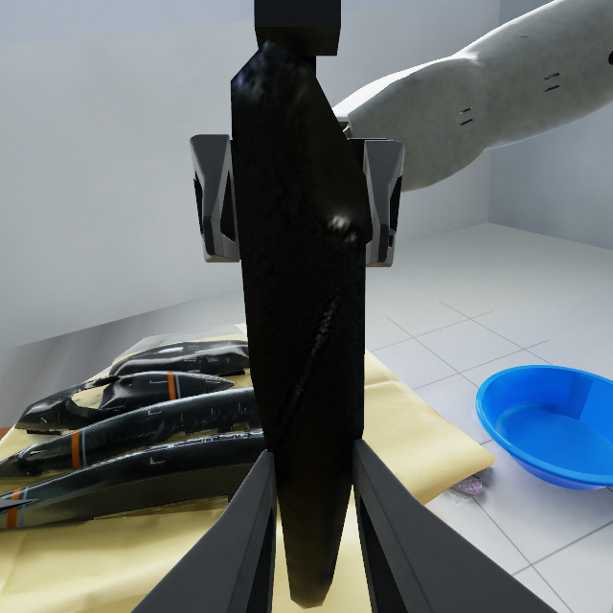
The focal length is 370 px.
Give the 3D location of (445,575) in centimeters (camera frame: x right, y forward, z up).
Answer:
(2.0, 5.3, -3.8)

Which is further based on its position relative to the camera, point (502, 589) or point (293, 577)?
point (293, 577)

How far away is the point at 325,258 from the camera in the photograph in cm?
8.1

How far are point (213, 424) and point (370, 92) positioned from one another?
36.7 centimetres

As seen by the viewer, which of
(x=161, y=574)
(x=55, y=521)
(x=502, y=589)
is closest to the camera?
(x=502, y=589)

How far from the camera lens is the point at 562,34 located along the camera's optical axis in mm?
298

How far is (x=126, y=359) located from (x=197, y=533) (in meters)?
0.326

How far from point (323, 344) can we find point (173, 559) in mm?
285

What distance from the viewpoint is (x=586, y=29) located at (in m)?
0.297

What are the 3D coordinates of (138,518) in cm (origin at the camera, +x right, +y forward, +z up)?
(-14.3, 31.5, -18.0)

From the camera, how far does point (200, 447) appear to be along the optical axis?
1.175ft

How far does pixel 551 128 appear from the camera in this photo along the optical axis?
1.136 feet

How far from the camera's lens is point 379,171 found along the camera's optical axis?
0.544 ft

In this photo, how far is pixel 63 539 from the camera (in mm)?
291

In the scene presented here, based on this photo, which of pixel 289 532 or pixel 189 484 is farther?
pixel 189 484

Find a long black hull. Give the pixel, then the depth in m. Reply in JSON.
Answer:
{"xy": [209, 416], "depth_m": 0.421}

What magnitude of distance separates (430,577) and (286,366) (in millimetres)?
51

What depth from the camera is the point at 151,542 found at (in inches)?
11.70
